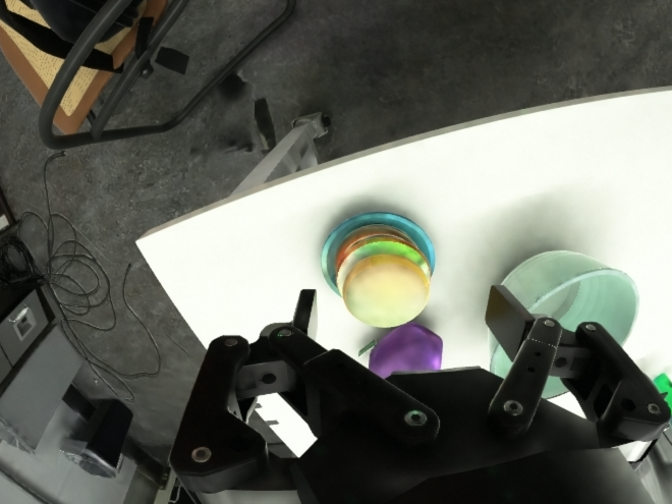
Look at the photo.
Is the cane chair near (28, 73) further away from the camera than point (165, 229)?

Yes.

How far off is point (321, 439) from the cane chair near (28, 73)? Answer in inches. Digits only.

37.0

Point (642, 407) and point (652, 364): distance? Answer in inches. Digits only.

23.7

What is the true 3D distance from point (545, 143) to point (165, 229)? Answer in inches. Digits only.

13.7

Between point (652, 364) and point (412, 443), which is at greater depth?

point (652, 364)

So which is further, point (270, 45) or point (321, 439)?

point (270, 45)

